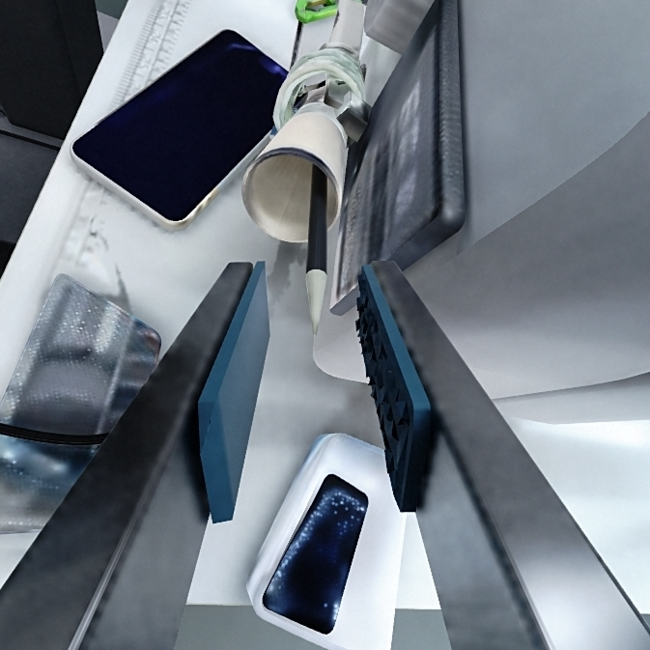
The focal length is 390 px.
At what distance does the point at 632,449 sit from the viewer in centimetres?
30.2

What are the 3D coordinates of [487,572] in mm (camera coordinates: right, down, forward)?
(13, 19, 31)

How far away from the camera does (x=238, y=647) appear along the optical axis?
82.4 centimetres

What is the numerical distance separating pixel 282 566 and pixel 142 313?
0.14m

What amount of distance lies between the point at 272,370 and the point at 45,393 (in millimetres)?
108

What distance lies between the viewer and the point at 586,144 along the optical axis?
0.07 metres

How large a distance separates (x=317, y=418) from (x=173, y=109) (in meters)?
0.21

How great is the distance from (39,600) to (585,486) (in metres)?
0.33

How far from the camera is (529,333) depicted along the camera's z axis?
112 millimetres

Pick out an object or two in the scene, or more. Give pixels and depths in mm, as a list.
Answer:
- black phone [212,94]: 249 mm
- black pencil [318,244]: 132 mm

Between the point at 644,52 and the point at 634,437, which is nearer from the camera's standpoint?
the point at 644,52

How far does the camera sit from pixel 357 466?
194 mm

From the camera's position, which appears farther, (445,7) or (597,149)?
(445,7)

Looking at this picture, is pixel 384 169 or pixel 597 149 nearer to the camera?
pixel 597 149

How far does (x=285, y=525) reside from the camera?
179 millimetres

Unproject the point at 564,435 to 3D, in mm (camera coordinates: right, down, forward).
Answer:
(169, 78, 283)

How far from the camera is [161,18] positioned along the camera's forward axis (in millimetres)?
265

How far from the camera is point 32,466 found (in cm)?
16.6
